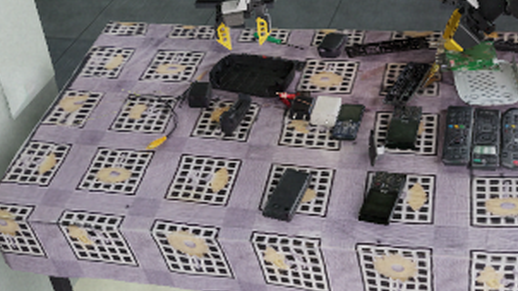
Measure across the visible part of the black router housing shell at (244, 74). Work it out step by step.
Actual span: about 19.4 cm
Edges: (211, 70), (293, 81)
Apparent span = sqrt((293 - 211)^2 + (81 - 70)^2) = 83 px
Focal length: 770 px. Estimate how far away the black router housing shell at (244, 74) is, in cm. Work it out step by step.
Distance = focal length * actual span / apparent span = 770 * 19.4 / 83 = 180.0 cm
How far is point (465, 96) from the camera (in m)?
1.572
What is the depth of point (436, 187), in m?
1.386
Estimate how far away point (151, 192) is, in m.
1.470
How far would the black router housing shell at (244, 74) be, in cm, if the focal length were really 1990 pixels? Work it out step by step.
Distance = focal length * actual span / apparent span = 1990 * 19.4 / 83 = 465.1 cm
